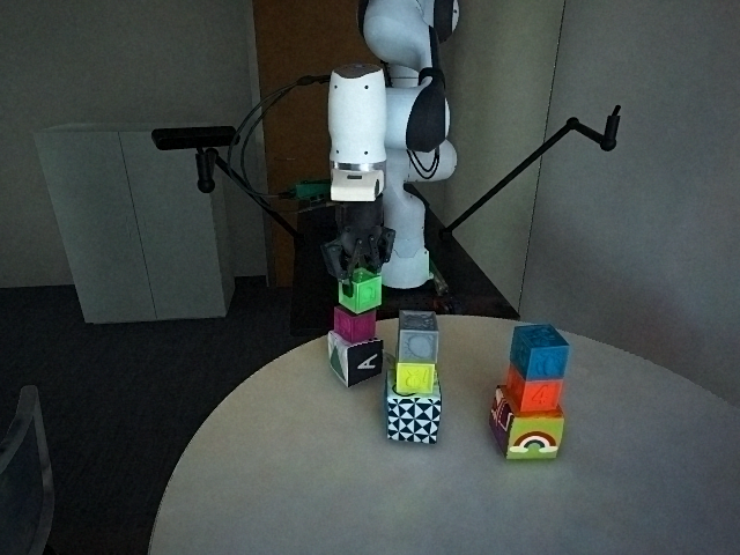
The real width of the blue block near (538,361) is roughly 8.3 centimeters.
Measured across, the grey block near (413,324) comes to 5.7 centimeters.
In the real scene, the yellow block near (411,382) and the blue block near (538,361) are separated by 17.9 centimeters, point to point.
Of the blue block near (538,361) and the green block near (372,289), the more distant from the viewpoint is the green block.
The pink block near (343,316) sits 80.8 centimeters from the camera.
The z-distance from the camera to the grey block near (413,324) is 65.5 centimeters.
